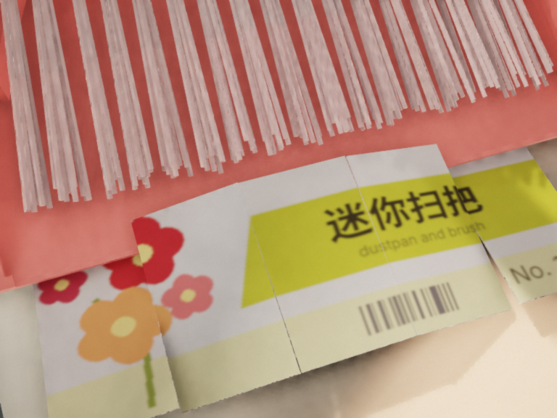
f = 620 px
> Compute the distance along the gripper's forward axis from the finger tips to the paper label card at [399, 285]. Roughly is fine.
That'd be 0.04 m.
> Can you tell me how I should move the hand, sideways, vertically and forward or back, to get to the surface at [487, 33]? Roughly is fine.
That's 0.05 m right, 0.03 m up and 0.08 m forward.
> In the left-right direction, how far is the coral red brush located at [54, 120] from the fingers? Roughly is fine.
Approximately 0.05 m left.
